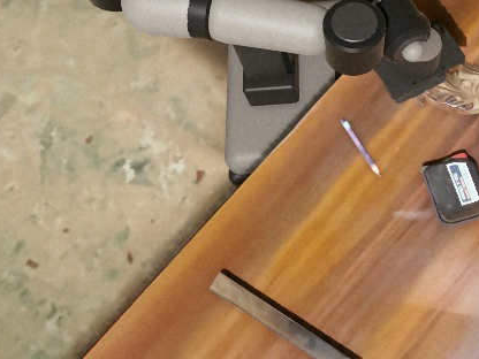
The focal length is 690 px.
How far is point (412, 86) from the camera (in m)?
0.833
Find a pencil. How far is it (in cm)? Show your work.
Position in the image: (360, 149)
Edges: (342, 119), (380, 177)
Span in the image = √((380 − 342)² + (177 − 119)²) = 69 px
Actual span ≈ 9.9 cm
Distance from the camera = focal length × actual span / span in the image = 690 × 9.9 / 69 = 99.0 cm
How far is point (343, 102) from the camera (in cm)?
98.8
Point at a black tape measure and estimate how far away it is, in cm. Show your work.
Position in the image: (460, 190)
Edges: (452, 156), (474, 220)
Span in the image = √((474 − 452)² + (220 − 156)²) = 68 px
Actual span ≈ 8.9 cm
Distance from the camera = focal length × actual span / span in the image = 690 × 8.9 / 68 = 90.3 cm
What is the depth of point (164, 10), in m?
0.720
